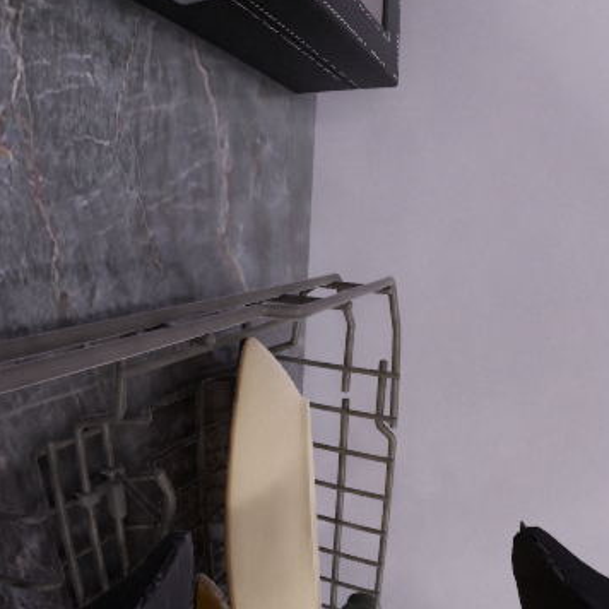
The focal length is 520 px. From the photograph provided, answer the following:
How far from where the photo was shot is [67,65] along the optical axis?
0.18m

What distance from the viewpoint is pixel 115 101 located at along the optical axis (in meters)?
0.21

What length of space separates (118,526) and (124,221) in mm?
145

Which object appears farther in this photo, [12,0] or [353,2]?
[353,2]

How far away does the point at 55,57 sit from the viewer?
177 millimetres

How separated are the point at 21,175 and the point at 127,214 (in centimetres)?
6.1

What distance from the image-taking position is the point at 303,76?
313 mm

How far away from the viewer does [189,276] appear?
0.28 metres

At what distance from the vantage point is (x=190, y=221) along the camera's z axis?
0.893 feet

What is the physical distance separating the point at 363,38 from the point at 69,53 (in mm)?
158

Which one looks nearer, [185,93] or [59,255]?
[59,255]

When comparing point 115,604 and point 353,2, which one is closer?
point 115,604

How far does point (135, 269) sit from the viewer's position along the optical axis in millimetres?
240

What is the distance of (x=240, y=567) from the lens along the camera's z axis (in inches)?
6.56

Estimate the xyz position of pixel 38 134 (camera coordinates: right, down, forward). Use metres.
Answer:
(-0.105, -0.064, 0.179)

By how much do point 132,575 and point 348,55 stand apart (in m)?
0.27

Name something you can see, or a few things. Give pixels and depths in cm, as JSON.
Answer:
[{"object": "beige plate", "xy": [274, 514], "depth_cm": 18.4}]

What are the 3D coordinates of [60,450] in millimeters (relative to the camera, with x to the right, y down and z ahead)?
(-107, 66, 206)
